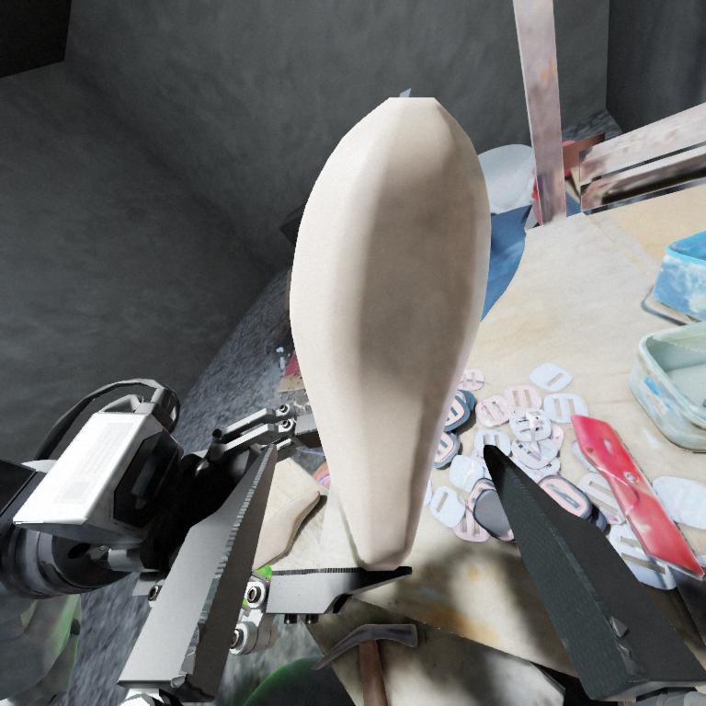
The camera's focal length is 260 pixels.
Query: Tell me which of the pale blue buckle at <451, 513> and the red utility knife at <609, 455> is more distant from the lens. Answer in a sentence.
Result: I'd go with the pale blue buckle.
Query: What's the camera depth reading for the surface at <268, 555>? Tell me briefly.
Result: Approximately 49.5 cm.
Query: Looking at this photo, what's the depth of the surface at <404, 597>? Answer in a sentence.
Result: That's 31.4 cm.
